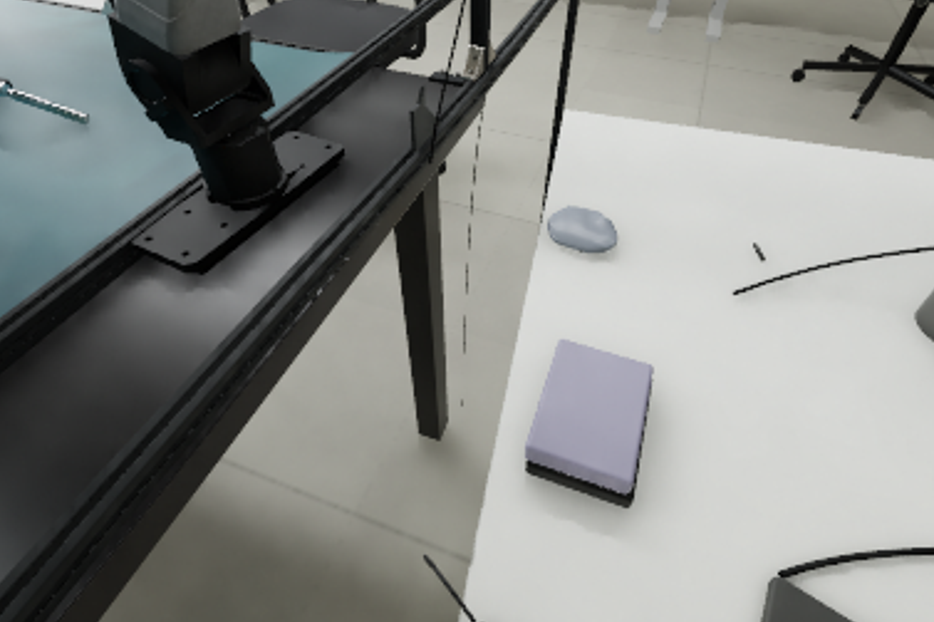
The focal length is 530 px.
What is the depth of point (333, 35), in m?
1.45
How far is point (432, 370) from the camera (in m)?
0.94
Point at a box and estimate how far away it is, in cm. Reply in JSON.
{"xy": [578, 434], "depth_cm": 31.2}
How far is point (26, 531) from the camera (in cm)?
28.0
